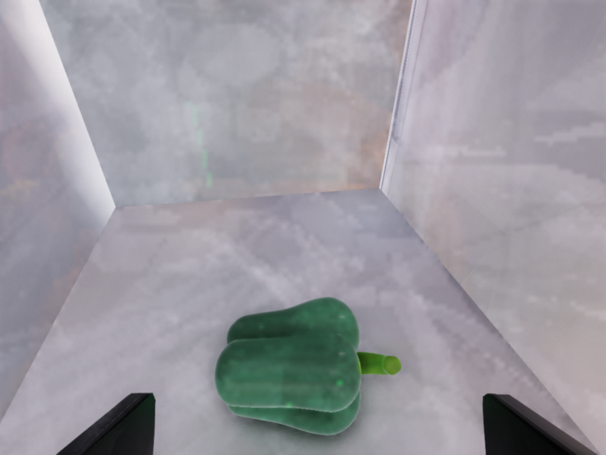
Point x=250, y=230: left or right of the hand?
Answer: Left for point x=250, y=230.
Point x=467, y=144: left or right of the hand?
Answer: Right for point x=467, y=144.
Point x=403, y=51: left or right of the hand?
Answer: Right for point x=403, y=51.
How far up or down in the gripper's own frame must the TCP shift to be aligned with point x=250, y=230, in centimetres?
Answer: Move 6.4 centimetres up.
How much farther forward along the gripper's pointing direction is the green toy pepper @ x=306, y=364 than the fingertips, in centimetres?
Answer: 1.1 centimetres more.
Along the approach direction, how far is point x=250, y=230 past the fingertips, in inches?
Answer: Still 5.7 inches.
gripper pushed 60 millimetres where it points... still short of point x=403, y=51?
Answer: Yes
